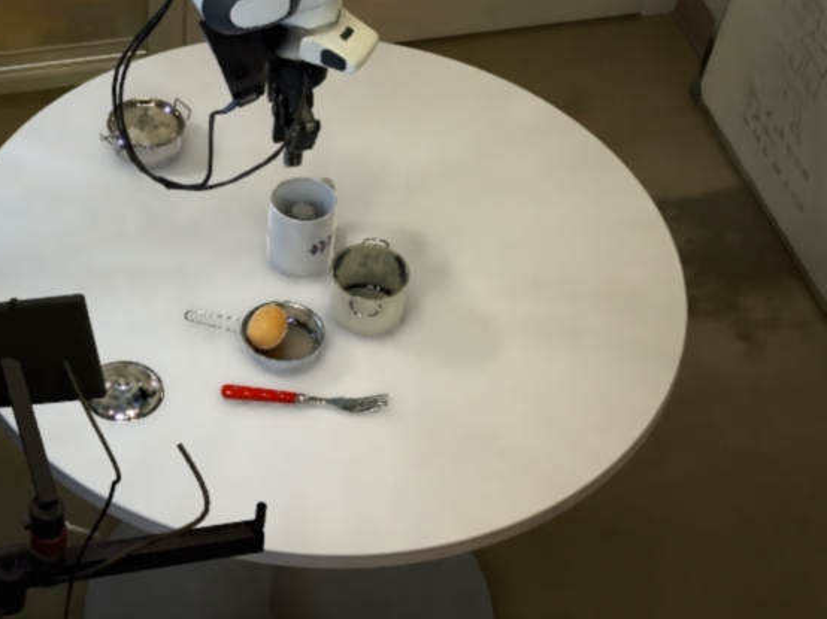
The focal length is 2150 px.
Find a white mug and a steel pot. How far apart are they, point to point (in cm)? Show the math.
White mug: at (308, 255), depth ≈ 262.0 cm
Steel pot: at (357, 309), depth ≈ 255.3 cm
Offset in the image plane ≈ 8.8 cm
Depth offset = 262.0 - 255.3 = 6.7 cm
Total distance = √(offset in the image plane² + depth offset²) = √(8.8² + 6.7²) = 11.1 cm
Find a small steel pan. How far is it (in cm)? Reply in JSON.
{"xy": [288, 352], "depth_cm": 255.6}
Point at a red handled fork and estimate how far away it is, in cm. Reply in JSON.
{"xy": [270, 397], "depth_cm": 248.9}
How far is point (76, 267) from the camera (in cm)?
263.4
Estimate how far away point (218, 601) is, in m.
3.161
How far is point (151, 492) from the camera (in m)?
2.388
